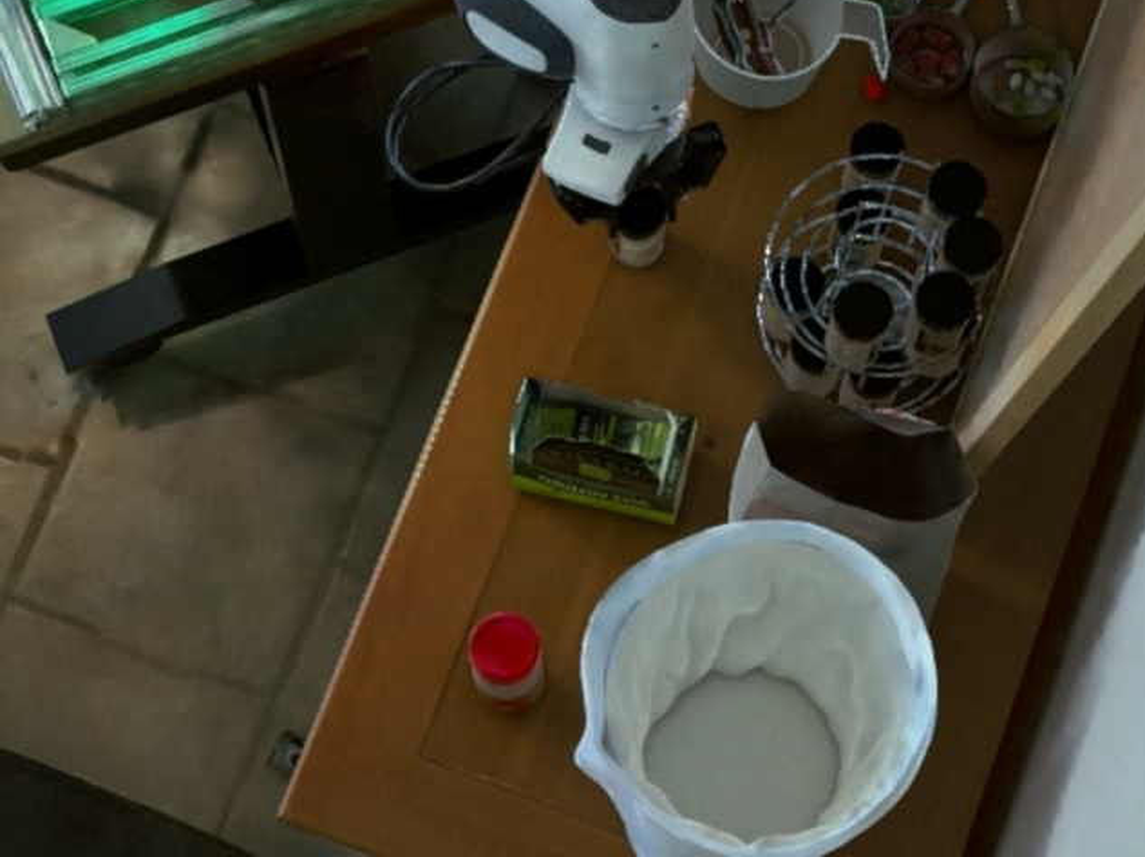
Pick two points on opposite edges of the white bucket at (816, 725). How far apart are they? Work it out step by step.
Real size ≈ 24.2 cm
Edges: (582, 688), (936, 688)
Size in the image = 936 − 582 = 354 px
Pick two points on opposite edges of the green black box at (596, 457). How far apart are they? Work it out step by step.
Real size ≈ 8.7 cm
Edges: (585, 504), (610, 398)
Size in the image = √((610 − 585)² + (504 − 398)²) = 109 px
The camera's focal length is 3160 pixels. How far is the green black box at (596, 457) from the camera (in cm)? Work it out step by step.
Depth = focal length × real size ÷ size in the image = 3160 × 8.7 ÷ 109 = 252.2 cm
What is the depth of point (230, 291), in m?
3.34
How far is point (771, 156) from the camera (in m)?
2.61
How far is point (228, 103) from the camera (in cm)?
354.6
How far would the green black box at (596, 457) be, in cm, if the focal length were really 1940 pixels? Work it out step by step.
Depth = focal length × real size ÷ size in the image = 1940 × 8.7 ÷ 109 = 154.8 cm
